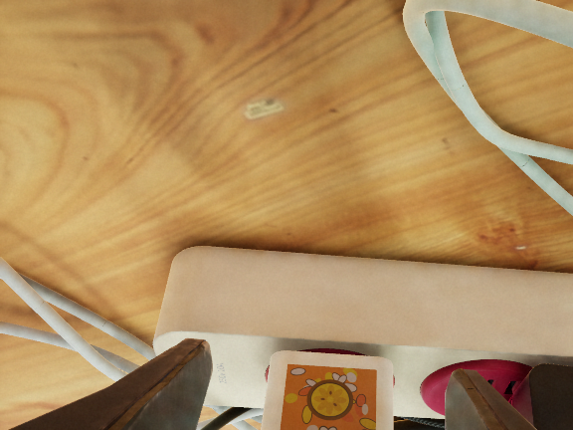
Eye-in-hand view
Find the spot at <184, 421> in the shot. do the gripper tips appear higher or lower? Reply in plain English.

The gripper tips are higher in the shot.

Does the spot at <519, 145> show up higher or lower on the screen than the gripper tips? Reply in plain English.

The spot at <519, 145> is higher in the picture.

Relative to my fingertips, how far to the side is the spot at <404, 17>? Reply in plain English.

About 13 mm to the right, I think.

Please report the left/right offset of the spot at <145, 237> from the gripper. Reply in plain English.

My estimate is 60 mm to the left.

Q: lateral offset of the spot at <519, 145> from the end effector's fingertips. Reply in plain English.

Roughly 40 mm to the right for the spot at <519, 145>.

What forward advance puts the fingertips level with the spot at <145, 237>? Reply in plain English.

Around 44 mm forward.

